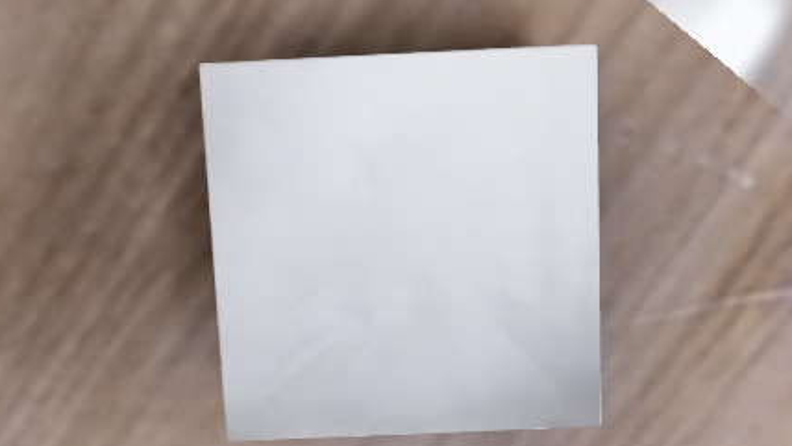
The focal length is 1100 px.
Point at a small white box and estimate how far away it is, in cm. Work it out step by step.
Pixel: (337, 291)
Edge pixels: (212, 251), (599, 234)
Size in the image = √((599 - 212)² + (251 - 234)²) = 387 px
Real size ≈ 5.3 cm
Depth = focal length · real size / size in the image = 1100 · 5.3 / 387 = 15.1 cm
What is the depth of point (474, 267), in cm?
15.1
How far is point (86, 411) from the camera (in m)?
0.21
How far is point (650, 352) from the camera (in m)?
0.21
